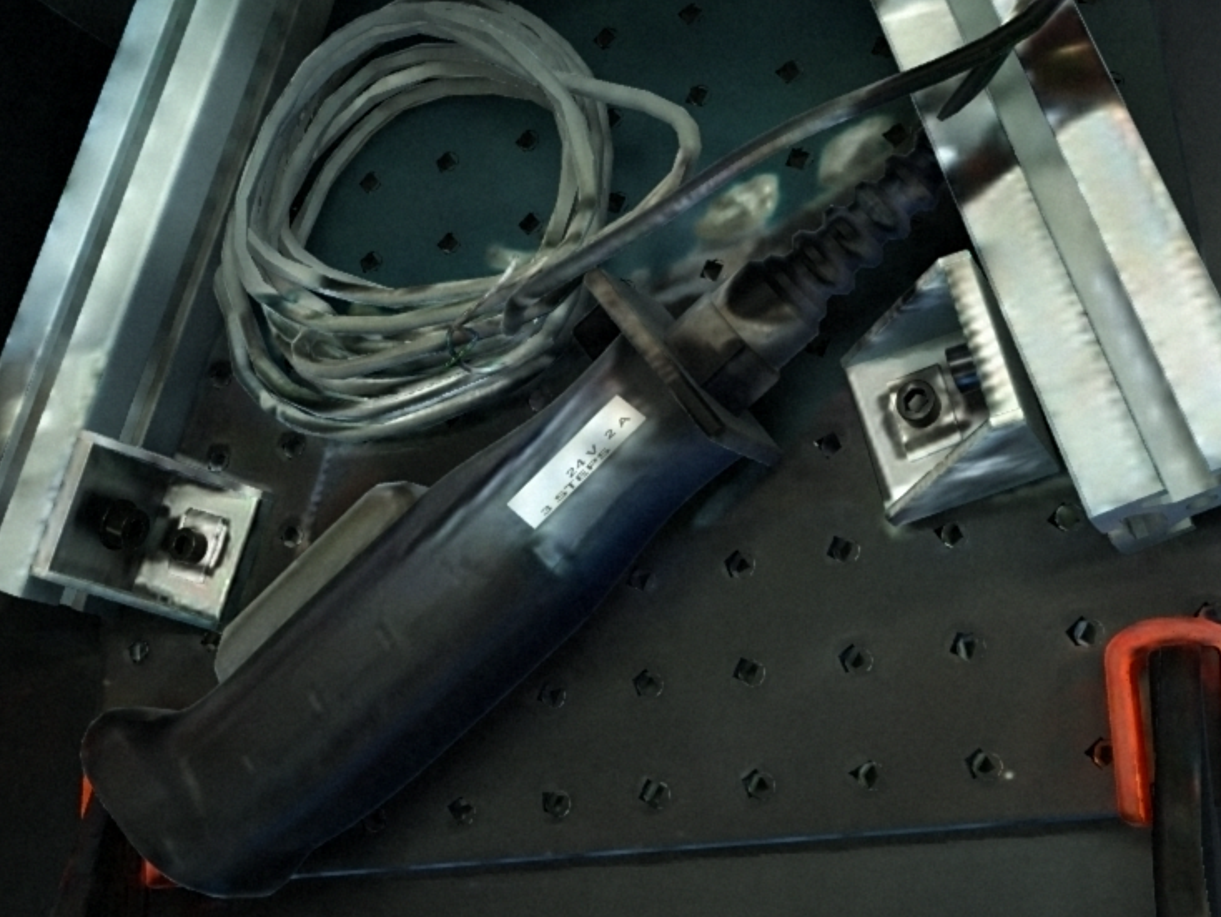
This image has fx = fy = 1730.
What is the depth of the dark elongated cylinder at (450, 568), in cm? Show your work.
Actual size ≈ 24.5 cm
Edges: (133, 845), (933, 148)
Apparent size = √((933 − 133)² + (845 − 148)²) = 1061 px
Depth = focal length × actual size / apparent size = 1730 × 24.5 / 1061 = 39.9 cm
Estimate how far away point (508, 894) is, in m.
0.420
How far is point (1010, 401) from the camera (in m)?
0.349
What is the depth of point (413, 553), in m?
0.399
